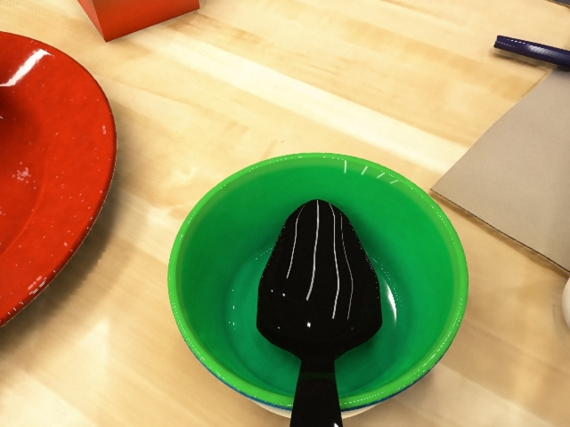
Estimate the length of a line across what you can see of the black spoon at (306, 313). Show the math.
True size ≈ 5.4 cm
Endpoints: (256, 313), (382, 313)
Size in the image = 382 - 256 = 126 px
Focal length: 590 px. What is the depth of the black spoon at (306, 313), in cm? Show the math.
Depth = focal length × true size / size in the image = 590 × 5.4 / 126 = 25.3 cm
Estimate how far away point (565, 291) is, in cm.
27.7
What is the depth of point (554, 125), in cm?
35.2
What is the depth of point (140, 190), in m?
0.333
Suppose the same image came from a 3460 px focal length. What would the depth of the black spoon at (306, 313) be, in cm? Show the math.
Depth = focal length × true size / size in the image = 3460 × 5.4 / 126 = 148.3 cm
